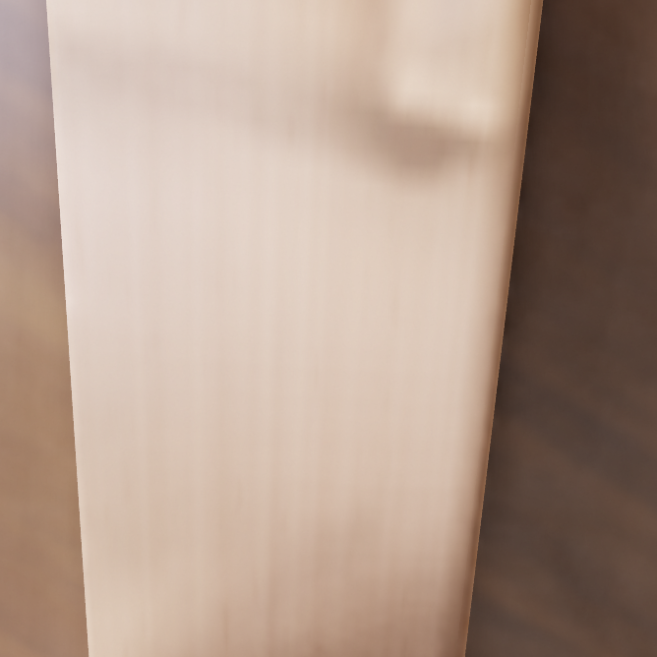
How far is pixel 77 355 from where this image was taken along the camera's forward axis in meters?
0.08

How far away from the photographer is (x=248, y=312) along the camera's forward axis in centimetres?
7.7

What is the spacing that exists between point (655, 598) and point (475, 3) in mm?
87

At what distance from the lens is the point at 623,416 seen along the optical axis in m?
0.13

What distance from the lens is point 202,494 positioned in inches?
3.27

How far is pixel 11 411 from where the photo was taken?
0.13 m

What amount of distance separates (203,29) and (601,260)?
0.196 feet

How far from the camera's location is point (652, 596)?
0.444ft

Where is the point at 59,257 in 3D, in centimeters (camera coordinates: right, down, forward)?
(-2.6, -0.7, 11.9)

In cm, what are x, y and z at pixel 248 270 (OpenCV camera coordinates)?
(-0.5, -0.4, 7.6)

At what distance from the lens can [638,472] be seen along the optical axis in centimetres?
12.9

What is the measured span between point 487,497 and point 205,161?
68 millimetres

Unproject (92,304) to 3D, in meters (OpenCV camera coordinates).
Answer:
(-0.015, -0.002, 0.077)

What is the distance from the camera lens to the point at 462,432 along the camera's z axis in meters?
0.08

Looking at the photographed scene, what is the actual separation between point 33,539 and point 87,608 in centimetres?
4.7

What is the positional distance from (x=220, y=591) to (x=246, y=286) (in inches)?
0.93

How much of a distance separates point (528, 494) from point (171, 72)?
0.241 feet

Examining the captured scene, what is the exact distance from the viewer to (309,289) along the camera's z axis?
0.08 meters
